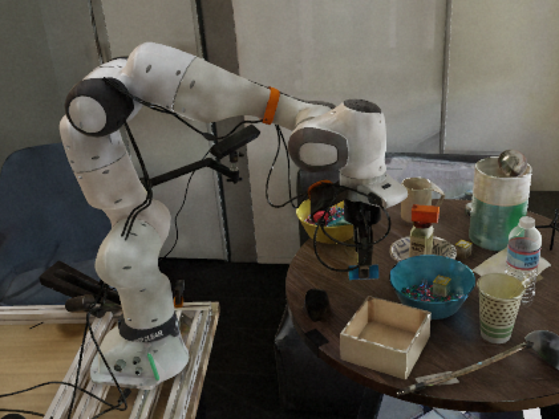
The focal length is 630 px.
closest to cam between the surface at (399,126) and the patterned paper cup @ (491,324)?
The patterned paper cup @ (491,324)
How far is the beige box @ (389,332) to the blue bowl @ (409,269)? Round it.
0.2 m
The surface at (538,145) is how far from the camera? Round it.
2.8 m
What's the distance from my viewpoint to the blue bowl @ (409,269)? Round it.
1.4 m
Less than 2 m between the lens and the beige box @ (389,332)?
Yes
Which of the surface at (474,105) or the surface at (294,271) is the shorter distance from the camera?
The surface at (294,271)
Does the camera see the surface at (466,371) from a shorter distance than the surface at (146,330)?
Yes
